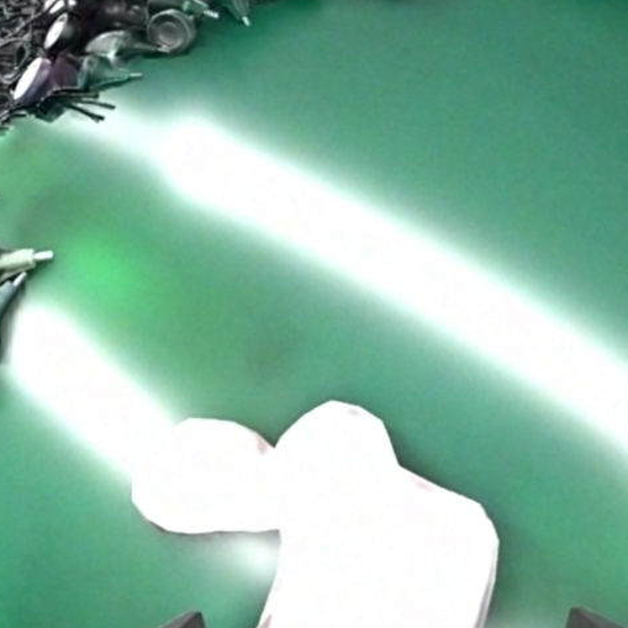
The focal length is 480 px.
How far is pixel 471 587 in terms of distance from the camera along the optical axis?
9.8cm

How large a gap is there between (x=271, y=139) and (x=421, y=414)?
136 millimetres

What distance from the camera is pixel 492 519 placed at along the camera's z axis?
0.429 ft

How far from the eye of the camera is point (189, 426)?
14.6cm

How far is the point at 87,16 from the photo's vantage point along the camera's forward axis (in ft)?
0.77

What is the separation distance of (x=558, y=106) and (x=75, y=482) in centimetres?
26.5

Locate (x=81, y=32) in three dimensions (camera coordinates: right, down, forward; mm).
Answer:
(-143, -172, 235)

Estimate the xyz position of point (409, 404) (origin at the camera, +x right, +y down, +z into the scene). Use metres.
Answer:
(0.031, 0.029, 0.150)

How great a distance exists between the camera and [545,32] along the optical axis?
0.762 feet

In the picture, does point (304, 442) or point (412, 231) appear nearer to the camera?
point (304, 442)

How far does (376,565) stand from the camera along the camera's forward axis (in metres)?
0.10

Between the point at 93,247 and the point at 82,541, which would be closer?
the point at 82,541

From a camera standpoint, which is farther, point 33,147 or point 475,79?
point 33,147

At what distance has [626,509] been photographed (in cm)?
12.5

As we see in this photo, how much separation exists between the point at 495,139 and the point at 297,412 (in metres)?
0.14

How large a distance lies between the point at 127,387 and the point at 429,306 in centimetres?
11.1

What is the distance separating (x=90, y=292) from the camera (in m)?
0.18
